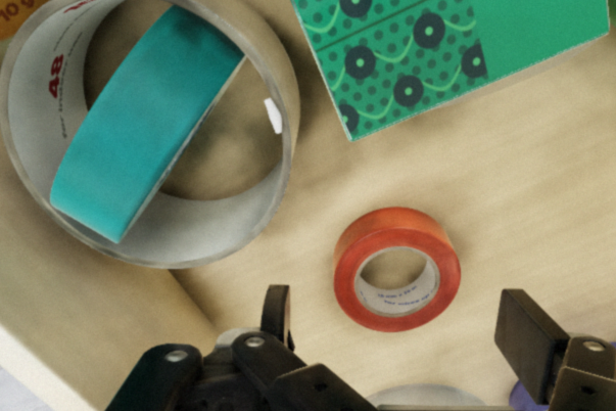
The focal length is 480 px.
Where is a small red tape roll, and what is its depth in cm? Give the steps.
Location: (406, 223)
Edge pixels: (333, 269), (460, 269)
Span in pixels = 460 − 333 = 127 px
True span ≈ 5.2 cm
Distance from the camera = focal length × true span / span in pixels = 480 × 5.2 / 127 = 19.7 cm
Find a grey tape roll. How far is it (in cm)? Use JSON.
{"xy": [40, 96], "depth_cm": 14.4}
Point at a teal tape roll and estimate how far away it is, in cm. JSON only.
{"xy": [114, 161], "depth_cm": 11.4}
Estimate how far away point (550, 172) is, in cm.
19.4
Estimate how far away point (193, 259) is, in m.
0.157
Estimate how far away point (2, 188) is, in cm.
14.8
